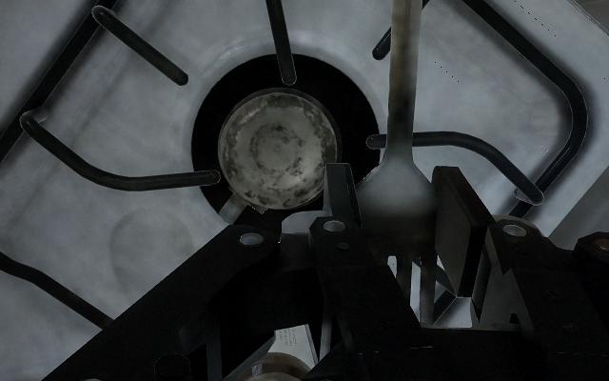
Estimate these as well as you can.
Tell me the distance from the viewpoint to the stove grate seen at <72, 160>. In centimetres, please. Approximately 24.8 cm.
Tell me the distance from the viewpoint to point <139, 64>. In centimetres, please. Approximately 29.4 cm.
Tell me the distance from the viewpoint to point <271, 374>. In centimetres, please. Approximately 22.7 cm.
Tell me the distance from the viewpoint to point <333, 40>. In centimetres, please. Approximately 29.7 cm.
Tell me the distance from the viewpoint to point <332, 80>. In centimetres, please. Approximately 35.5 cm.
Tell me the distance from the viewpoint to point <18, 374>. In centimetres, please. Approximately 31.7 cm.
